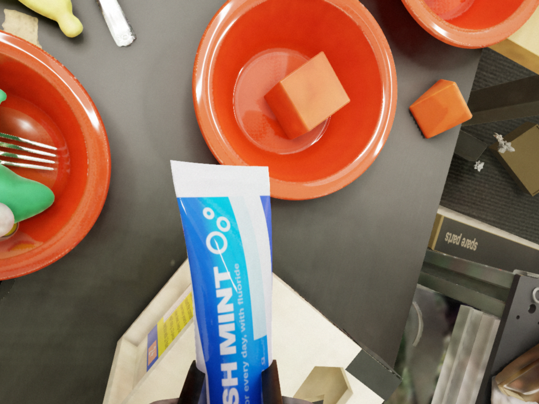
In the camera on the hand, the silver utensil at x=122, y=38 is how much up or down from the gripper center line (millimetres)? Nudge it 202 mm up.
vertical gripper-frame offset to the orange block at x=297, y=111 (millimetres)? You need 142 mm up.
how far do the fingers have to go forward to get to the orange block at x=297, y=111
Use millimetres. 173 mm along the approach axis.
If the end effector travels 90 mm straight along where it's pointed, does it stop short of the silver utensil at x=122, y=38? yes
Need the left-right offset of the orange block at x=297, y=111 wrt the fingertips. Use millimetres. Close to 45 mm right.
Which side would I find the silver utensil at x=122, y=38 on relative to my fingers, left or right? Confirmed: left.
